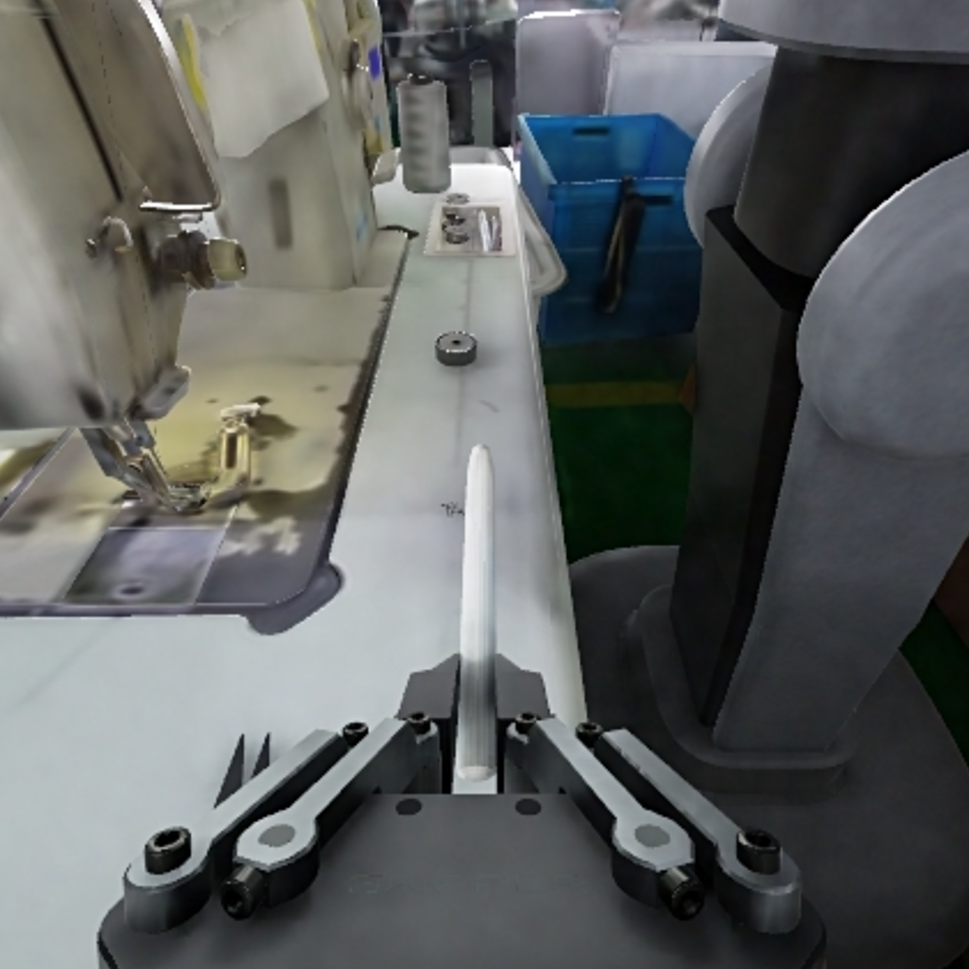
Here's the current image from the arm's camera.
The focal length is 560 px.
Prompt: In the wrist camera image, does the gripper need to move up or down to point straight at the sewing machine slide plate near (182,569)?
Response: up

Prompt: How deep is the cream sewing machine near (222,58) relative to the fingertips, in the gripper's pointing direction (inches)? Digits only.
Response: 3.8

Prompt: Along the gripper's pointing direction, would the sewing machine slide plate lie beyond a 7 inches advance? (Y/N)
Response: N

Prompt: What two moves in the plane normal to the approach direction would put the TCP in line with the cream sewing machine near (222,58) (inches)? Digits only. Count right and up as positive.
Response: -4.8, 10.1

Prompt: To get my fingers lined up with the sewing machine slide plate, which way and how far do I move sideways (inches)? Digits only. Positive means right.
Response: -5.8

